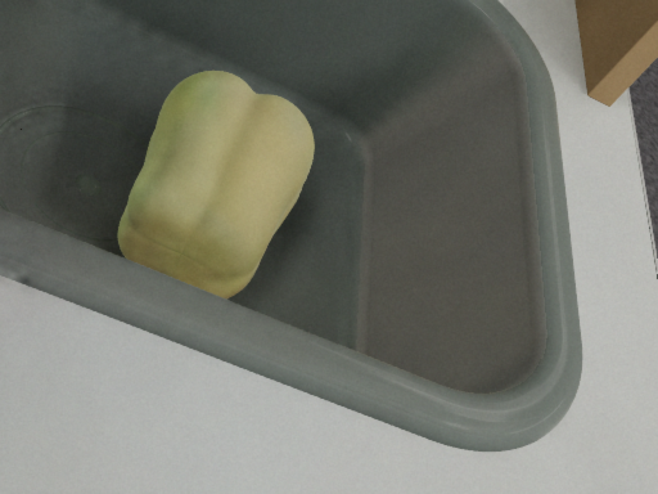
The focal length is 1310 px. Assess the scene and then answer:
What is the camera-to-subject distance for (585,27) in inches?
17.07

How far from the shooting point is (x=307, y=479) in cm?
26.4

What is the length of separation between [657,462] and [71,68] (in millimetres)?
205

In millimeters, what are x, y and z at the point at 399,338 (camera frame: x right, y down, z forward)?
(20, 26, 371)

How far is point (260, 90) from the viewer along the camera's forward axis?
43.4cm

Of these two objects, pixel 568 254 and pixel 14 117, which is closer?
pixel 568 254

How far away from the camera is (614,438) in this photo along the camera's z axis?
320 mm

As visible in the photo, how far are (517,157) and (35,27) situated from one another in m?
0.15

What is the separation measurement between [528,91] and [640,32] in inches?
1.64

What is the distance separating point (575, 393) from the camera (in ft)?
1.04

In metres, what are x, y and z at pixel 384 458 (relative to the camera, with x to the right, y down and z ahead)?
(0.012, 0.045, 0.277)

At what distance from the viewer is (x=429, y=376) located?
0.35 m

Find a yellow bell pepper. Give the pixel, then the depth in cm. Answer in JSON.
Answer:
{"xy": [206, 149], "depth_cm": 34.6}

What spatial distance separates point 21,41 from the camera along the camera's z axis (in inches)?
15.48

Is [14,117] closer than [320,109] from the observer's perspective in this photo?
Yes

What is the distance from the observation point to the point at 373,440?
27.9 cm

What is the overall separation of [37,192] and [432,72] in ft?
0.44
